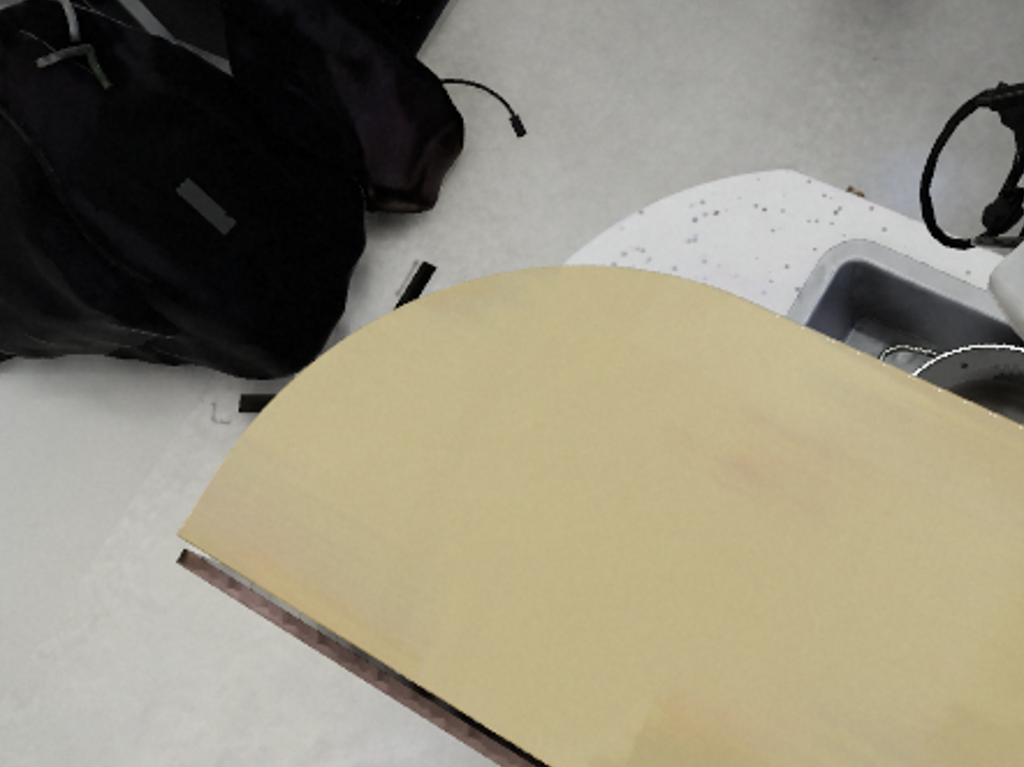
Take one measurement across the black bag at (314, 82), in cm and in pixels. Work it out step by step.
Actual size ≈ 16.3 cm
Endpoints: (268, 126), (379, 22)
Apparent size = √((379 − 268)² + (126 − 22)²) = 152 px
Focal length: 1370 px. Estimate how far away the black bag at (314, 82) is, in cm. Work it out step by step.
Depth = focal length × actual size ÷ apparent size = 1370 × 16.3 ÷ 152 = 146.9 cm
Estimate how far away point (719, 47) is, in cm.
159.9
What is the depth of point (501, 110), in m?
1.642
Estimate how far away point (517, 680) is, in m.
0.408
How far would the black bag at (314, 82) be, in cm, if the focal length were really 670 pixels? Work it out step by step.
Depth = focal length × actual size ÷ apparent size = 670 × 16.3 ÷ 152 = 71.8 cm
